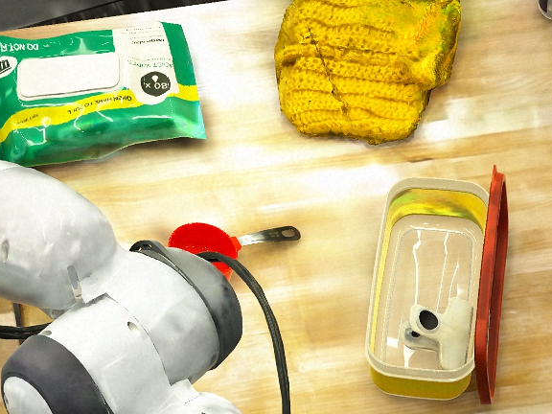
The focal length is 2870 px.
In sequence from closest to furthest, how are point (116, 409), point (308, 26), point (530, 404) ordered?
point (116, 409)
point (530, 404)
point (308, 26)

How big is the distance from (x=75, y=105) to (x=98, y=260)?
71.2 cm

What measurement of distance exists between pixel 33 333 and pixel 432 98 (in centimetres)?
74.5

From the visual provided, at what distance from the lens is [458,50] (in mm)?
3143

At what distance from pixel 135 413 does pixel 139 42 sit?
858 mm

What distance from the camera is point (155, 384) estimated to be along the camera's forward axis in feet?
7.629

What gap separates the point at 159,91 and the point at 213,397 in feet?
2.515

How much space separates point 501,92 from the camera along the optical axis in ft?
10.194

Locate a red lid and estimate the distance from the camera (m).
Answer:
(495, 283), 2.949 m

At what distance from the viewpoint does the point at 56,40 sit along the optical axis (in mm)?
3106

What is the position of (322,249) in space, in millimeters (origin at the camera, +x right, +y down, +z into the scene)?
(48, 44, 2991)

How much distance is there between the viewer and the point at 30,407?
7.536ft

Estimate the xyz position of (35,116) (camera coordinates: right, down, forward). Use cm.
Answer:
(-25.5, -9.6, 304.3)

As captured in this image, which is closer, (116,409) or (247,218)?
(116,409)

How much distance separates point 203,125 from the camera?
3059mm

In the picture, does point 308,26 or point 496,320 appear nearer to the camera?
point 496,320

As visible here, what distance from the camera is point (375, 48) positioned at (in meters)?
3.104

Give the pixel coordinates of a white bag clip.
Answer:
(440, 339)

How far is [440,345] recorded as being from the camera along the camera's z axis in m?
2.876
